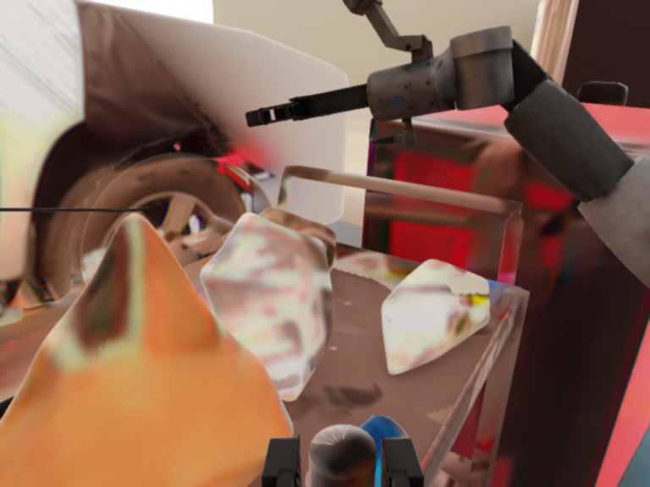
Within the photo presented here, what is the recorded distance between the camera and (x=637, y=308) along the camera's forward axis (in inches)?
23.72

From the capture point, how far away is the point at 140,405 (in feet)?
0.931

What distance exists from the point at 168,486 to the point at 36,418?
3.30 inches

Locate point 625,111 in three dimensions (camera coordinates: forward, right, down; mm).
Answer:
(1015, 631, -279)

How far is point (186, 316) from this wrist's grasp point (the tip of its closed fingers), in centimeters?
19.5

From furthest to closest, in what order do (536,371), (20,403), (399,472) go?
(536,371) → (20,403) → (399,472)

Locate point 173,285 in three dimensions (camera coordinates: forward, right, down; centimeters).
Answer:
(31.8, -10.0, 2.8)

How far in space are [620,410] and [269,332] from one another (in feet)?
1.762

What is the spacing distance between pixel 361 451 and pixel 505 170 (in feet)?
2.030

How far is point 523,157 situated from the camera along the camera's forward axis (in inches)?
25.71

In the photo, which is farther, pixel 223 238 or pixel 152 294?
pixel 223 238

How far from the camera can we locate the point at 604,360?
64.5cm

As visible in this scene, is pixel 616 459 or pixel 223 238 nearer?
pixel 223 238

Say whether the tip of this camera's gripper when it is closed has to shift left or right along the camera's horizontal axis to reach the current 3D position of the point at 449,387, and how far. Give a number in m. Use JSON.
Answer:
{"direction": "right", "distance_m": 0.125}

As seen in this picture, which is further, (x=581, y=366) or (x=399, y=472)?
(x=581, y=366)

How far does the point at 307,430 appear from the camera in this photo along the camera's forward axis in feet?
1.430

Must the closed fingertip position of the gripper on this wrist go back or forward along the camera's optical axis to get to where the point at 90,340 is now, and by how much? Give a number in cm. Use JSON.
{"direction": "forward", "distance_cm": 14.0}

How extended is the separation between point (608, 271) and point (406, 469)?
1.959 feet

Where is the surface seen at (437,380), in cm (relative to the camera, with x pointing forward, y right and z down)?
(51.1, 11.9, 14.6)

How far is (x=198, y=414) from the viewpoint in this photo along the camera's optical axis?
301 millimetres

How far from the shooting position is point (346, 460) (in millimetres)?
124

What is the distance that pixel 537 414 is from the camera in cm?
73.2

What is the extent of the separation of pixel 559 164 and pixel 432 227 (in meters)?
0.323

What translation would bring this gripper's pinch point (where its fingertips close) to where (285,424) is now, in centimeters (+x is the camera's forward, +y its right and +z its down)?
(20.1, -3.3, 6.6)

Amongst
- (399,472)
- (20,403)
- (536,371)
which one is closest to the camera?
(399,472)

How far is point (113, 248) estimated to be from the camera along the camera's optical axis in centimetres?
31.4

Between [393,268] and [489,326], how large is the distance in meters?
0.164
